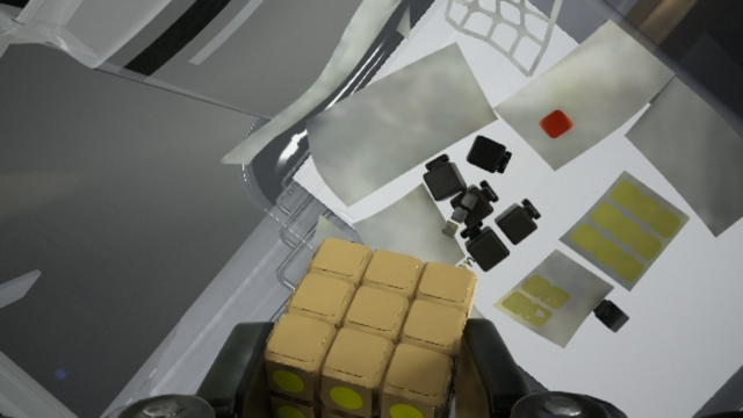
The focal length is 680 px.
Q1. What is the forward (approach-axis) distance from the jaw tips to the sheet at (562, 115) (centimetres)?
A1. 31.8 cm

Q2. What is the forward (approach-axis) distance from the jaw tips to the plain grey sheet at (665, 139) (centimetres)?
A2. 31.9 cm

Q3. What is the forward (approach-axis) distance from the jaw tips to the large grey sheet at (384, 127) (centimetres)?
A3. 33.0 cm

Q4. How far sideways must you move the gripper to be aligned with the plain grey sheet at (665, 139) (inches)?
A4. Right 7.5 in

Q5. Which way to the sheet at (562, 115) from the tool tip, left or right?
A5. Right

